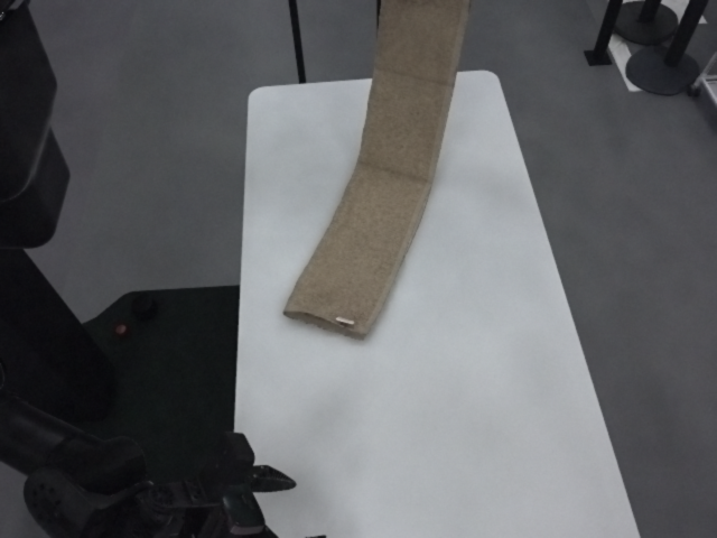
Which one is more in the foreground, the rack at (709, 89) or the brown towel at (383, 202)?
The brown towel.
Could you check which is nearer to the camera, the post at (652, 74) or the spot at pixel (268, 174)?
The spot at pixel (268, 174).
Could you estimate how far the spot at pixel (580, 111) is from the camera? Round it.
2.6 metres.
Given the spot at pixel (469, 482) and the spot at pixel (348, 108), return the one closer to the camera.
The spot at pixel (469, 482).
